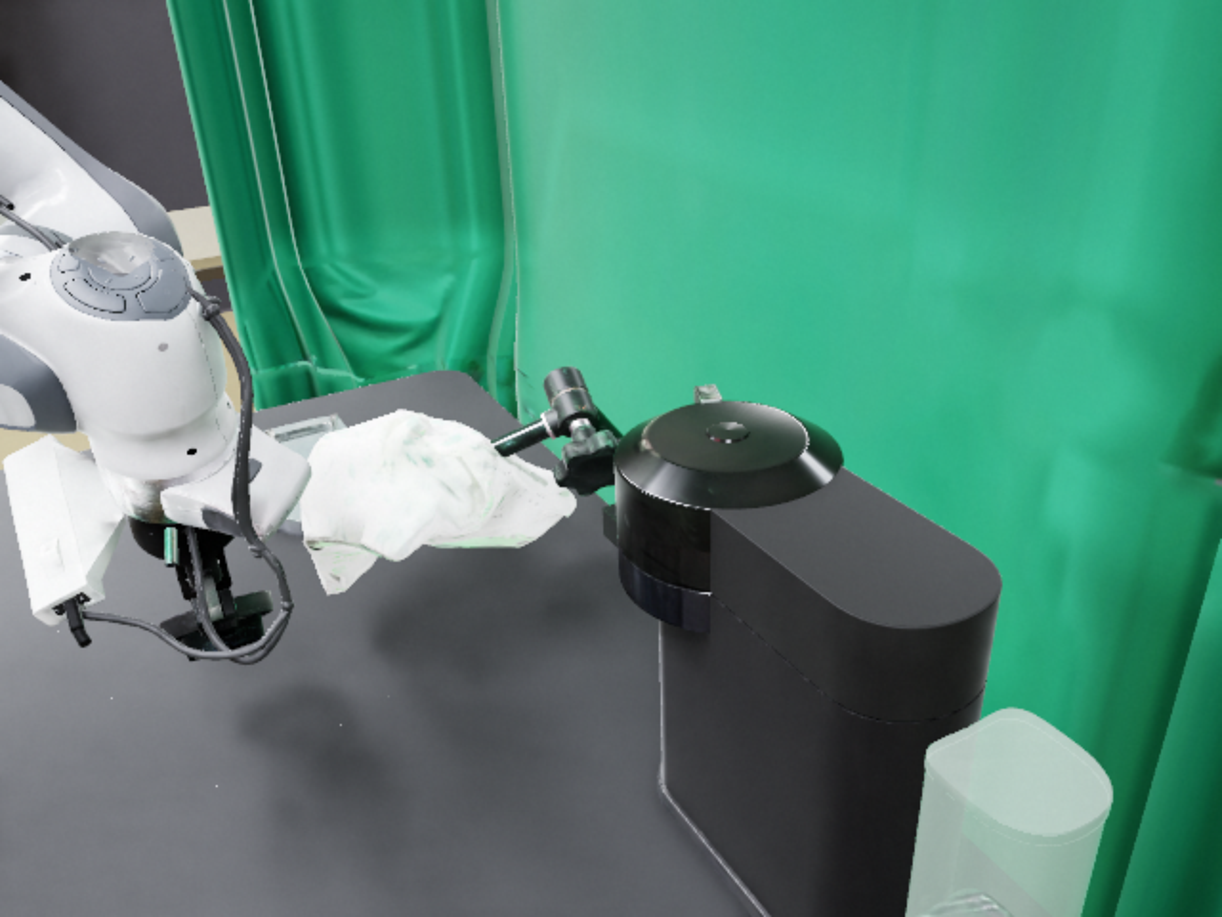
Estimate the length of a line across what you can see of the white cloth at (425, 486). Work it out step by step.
Physical size ≈ 20.5 cm
Endpoints: (301, 519), (524, 461)
Size in pixels = sqrt((524 - 301)^2 + (519 - 461)^2) = 230 px
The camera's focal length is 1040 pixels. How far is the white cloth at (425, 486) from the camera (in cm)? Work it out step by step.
Depth = focal length * physical size / size in pixels = 1040 * 20.5 / 230 = 92.7 cm
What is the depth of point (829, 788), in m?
0.58
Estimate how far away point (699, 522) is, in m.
0.62
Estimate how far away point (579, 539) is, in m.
1.14
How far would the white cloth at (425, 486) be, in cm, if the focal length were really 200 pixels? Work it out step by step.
Depth = focal length * physical size / size in pixels = 200 * 20.5 / 230 = 17.8 cm
